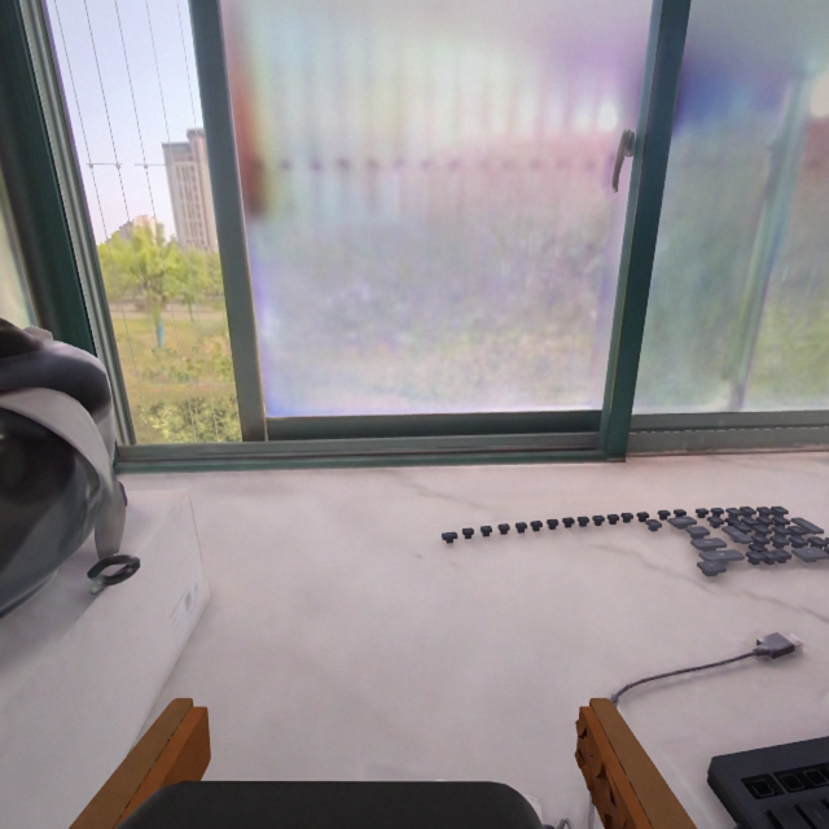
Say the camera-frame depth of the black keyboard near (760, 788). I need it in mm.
Roughly 294 millimeters.
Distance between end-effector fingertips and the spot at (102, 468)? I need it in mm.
Roughly 262 millimeters.
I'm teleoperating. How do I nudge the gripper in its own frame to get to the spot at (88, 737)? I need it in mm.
Left: 203 millimeters, down: 168 millimeters, forward: 178 millimeters.
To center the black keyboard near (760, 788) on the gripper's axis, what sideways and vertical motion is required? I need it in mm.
Right: 230 millimeters, down: 206 millimeters.
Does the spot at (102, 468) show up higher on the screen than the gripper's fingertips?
Yes.
